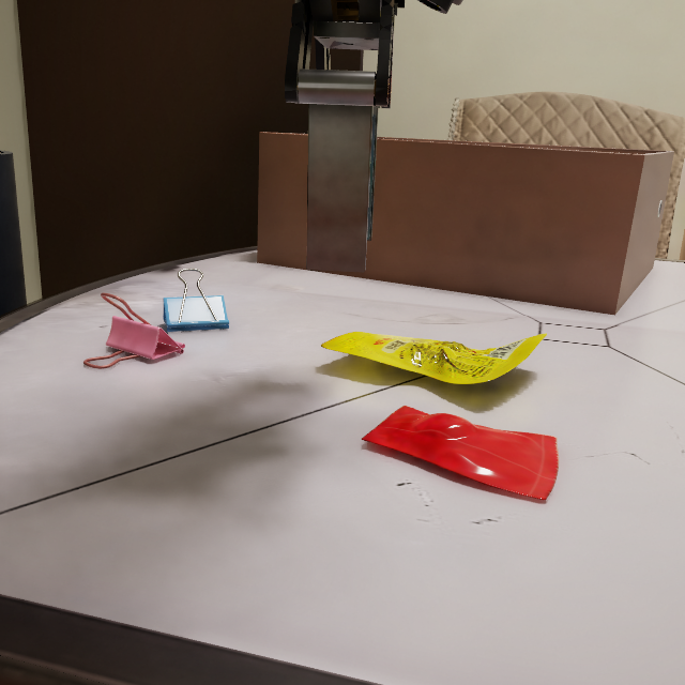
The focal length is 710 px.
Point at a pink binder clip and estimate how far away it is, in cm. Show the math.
Location: (138, 345)
Edges: (109, 332), (183, 351)
Apparent size = √((183 - 109)² + (351 - 332)²) = 76 px
Real size ≈ 4.5 cm
Depth = focal length · real size / apparent size = 710 · 4.5 / 76 = 42.0 cm
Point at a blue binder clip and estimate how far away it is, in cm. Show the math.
Location: (180, 318)
Edges: (162, 301), (223, 297)
Apparent size = √((223 - 162)² + (301 - 297)²) = 61 px
Real size ≈ 4.0 cm
Depth = focal length · real size / apparent size = 710 · 4.0 / 61 = 46.6 cm
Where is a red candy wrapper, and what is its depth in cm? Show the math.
Location: (432, 444)
Edges: (377, 425), (558, 470)
Apparent size = √((558 - 377)² + (470 - 425)²) = 187 px
Real size ≈ 7.8 cm
Depth = focal length · real size / apparent size = 710 · 7.8 / 187 = 29.6 cm
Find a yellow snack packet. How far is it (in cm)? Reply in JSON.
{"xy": [397, 351], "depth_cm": 39.8}
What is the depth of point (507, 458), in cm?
29.0
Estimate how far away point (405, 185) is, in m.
0.61
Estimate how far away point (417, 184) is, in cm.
60.5
